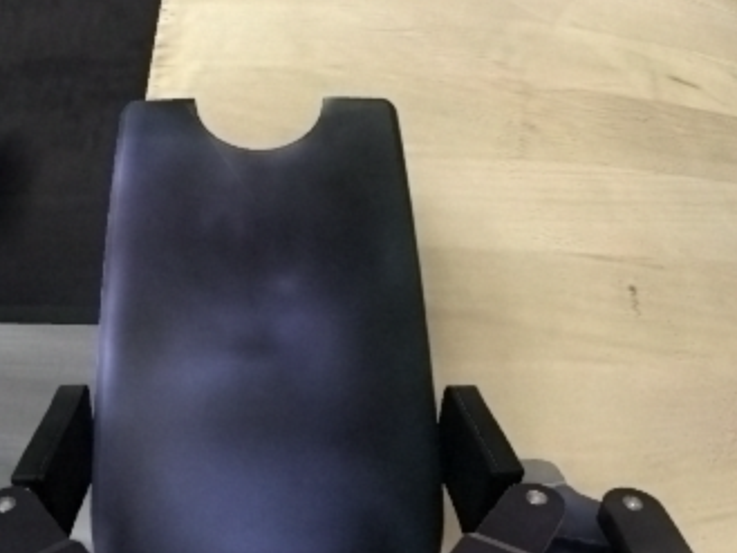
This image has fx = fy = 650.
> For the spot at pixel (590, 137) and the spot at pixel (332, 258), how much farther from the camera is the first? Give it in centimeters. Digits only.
11.1
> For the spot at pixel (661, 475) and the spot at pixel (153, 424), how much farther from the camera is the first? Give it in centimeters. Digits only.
7.7
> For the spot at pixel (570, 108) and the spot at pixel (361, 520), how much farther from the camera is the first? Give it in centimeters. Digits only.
14.1
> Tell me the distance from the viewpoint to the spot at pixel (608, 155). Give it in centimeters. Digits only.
27.2
